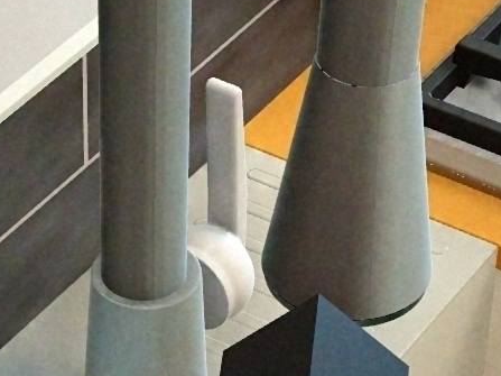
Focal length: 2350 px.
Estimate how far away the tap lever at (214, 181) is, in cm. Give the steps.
Real size: about 8.2 cm
Opposite edges: (208, 79), (224, 320)
Apparent size = sqrt((224 - 208)^2 + (320 - 79)^2) = 242 px
Distance = focal length * real size / apparent size = 2350 * 8.2 / 242 = 79.6 cm
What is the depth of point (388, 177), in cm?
62.0
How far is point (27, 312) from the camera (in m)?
0.820
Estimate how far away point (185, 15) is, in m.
0.668
